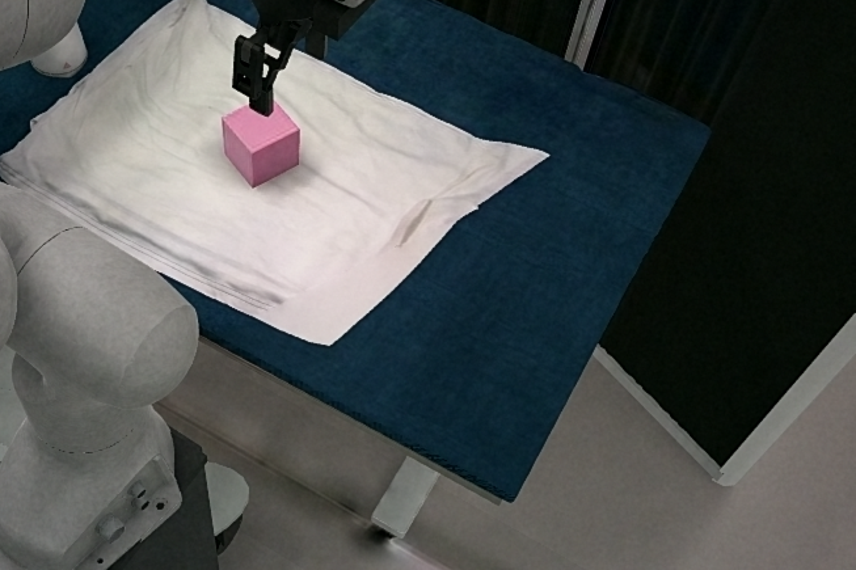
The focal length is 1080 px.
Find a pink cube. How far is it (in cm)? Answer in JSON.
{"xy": [268, 156], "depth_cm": 130.5}
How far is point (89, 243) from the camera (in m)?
0.820
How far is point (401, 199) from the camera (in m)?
1.340
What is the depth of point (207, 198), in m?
1.324
